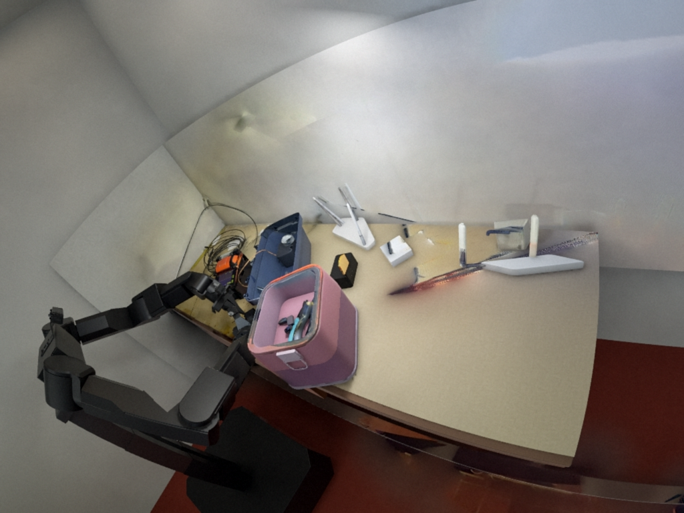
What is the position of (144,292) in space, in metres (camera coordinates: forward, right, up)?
(1.013, -0.727, -0.132)

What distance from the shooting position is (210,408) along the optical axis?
1.936ft

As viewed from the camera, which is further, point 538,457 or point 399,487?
point 399,487

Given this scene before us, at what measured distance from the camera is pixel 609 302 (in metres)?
0.912

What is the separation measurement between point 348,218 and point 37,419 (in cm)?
190.3

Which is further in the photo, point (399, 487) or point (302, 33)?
point (399, 487)

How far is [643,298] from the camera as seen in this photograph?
0.794m

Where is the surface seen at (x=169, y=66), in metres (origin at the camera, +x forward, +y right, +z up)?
(1.083, -0.760, 0.836)

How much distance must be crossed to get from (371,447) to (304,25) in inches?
64.54

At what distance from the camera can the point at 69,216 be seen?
113.5 cm

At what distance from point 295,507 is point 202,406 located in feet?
2.799

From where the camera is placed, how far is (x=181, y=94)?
1203 mm

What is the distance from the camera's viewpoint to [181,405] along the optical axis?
56.9 centimetres

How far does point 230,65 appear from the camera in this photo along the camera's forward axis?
96.1 cm

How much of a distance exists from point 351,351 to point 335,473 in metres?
0.910

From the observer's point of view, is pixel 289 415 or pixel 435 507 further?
pixel 289 415

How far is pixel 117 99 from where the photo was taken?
4.055ft
